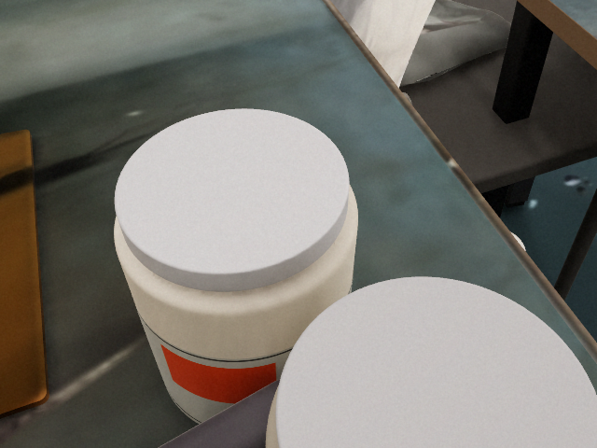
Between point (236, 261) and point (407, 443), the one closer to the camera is point (407, 443).
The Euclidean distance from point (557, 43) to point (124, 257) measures 763mm.
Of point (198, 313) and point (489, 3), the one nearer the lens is point (198, 313).
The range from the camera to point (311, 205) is 214mm.
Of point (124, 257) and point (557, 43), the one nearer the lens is point (124, 257).
